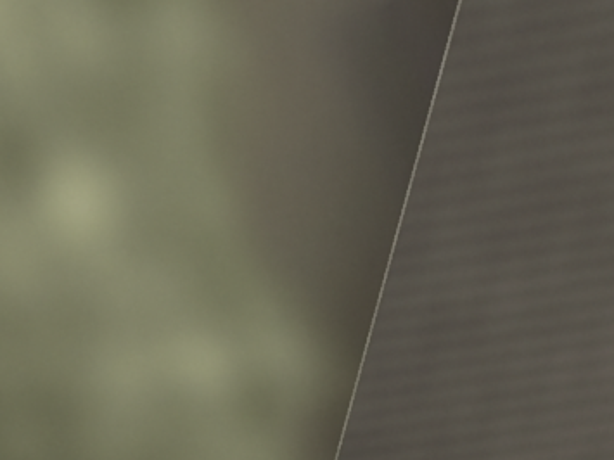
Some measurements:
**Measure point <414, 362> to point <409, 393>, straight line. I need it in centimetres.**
They're about 0.2 centimetres apart.

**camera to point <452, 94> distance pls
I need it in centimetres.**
Its depth is about 8.0 centimetres.

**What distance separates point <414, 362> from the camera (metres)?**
Point <414, 362> sits about 0.087 metres away.

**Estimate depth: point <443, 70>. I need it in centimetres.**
7.9 centimetres, roughly.

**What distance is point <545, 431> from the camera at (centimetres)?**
Roughly 8.8 centimetres from the viewpoint.

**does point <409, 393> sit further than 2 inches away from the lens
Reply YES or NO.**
YES.

